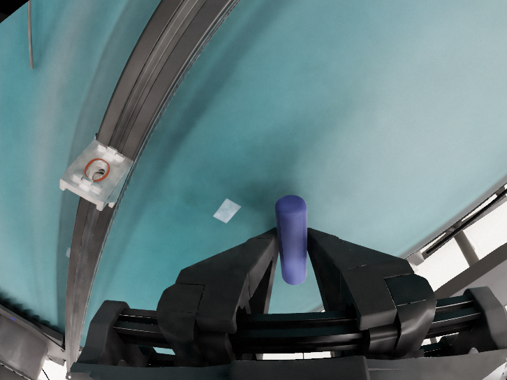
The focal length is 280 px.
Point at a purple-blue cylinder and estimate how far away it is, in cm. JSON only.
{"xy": [297, 223], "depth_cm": 13.5}
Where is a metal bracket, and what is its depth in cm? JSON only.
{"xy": [86, 186], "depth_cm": 7.7}
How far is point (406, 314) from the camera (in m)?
0.073
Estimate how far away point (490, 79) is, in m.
0.109
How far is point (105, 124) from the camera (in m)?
0.086
